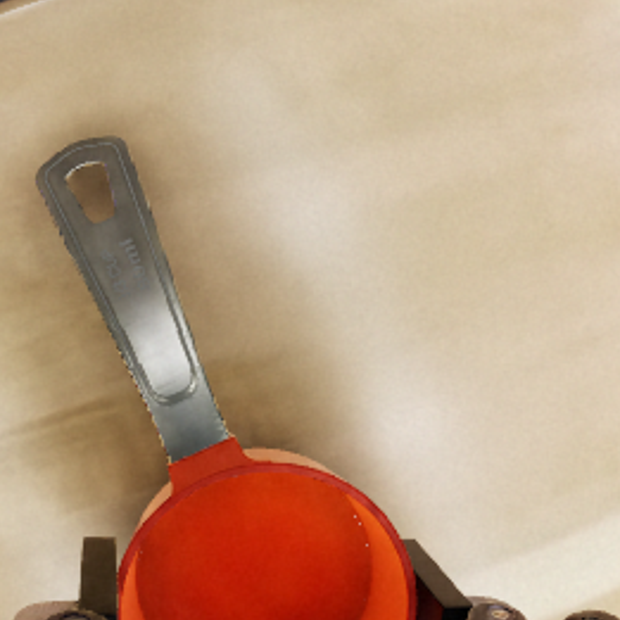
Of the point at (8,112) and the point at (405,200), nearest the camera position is the point at (8,112).
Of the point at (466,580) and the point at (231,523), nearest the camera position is the point at (231,523).
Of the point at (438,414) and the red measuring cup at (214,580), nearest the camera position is the red measuring cup at (214,580).
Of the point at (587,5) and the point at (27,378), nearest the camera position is the point at (27,378).
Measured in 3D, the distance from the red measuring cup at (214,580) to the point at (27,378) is 6.6 cm.
